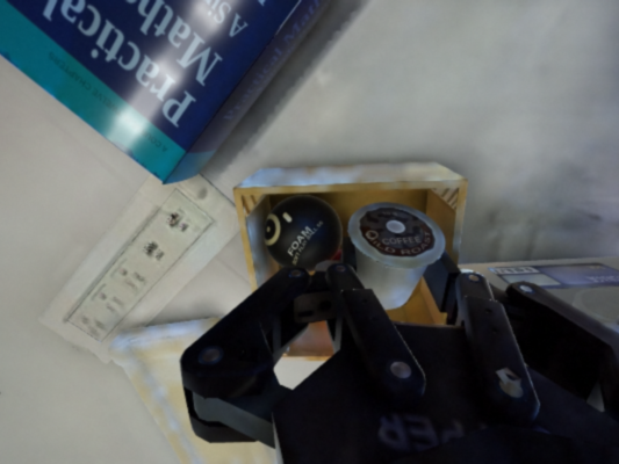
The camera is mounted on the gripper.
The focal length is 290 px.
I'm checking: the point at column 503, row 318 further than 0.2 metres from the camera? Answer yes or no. no
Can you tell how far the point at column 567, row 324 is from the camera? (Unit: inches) It's 3.6 inches away.
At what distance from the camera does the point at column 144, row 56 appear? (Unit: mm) Estimated at 167 millimetres.
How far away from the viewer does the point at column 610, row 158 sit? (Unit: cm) I'd say 19.3 centimetres.
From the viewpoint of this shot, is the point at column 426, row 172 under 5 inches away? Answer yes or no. no
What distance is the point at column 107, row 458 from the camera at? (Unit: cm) About 39.3 centimetres from the camera.
